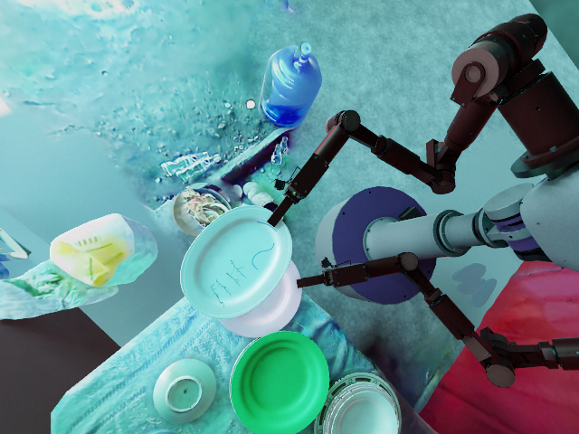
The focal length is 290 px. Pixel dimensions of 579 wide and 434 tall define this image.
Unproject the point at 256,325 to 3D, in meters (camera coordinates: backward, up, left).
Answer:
(-0.744, -0.275, 0.081)

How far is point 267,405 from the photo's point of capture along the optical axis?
0.718 m

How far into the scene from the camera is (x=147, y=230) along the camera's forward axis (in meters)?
1.332

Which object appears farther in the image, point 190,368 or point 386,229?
point 386,229

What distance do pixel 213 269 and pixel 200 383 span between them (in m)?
0.287

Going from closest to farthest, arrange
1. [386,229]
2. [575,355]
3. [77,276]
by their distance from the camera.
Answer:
1. [575,355]
2. [77,276]
3. [386,229]

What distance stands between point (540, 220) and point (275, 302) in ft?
2.068

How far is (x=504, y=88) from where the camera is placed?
1.614ft

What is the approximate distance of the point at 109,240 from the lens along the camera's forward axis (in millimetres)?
983

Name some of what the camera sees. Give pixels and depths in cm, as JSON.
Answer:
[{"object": "plastic bag", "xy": [99, 245], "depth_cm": 97.0}, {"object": "upturned saucer", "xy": [182, 388], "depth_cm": 68.7}, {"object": "green plate", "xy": [292, 372], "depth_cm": 74.1}, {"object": "oval platter", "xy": [226, 271], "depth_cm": 64.6}]

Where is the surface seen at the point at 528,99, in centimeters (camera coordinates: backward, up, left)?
(-47.6, 20.4, -41.8)

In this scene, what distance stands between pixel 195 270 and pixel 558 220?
0.722m

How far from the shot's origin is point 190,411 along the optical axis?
68.5cm

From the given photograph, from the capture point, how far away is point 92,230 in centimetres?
97.7

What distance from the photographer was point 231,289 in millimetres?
642

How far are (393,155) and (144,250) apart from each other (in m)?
0.964

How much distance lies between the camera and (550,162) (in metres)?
0.468

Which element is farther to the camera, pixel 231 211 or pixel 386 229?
pixel 386 229
